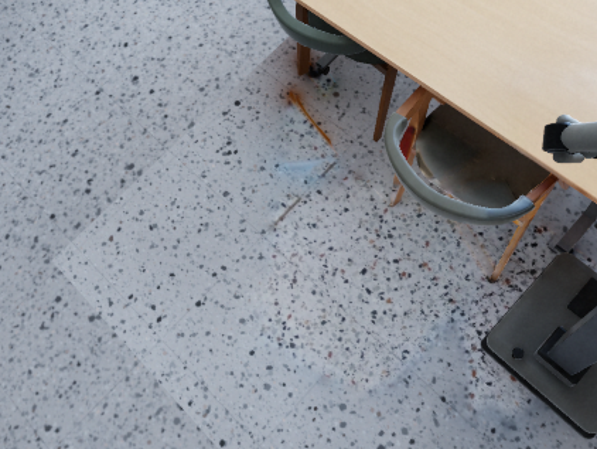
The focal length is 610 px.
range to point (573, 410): 2.1 meters.
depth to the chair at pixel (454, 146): 2.2 meters.
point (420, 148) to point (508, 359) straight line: 0.8 meters.
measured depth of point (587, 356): 1.8 meters.
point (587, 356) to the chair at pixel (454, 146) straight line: 0.8 meters.
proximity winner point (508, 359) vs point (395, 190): Point (508, 359).
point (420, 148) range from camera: 2.2 meters.
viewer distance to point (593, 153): 1.5 meters.
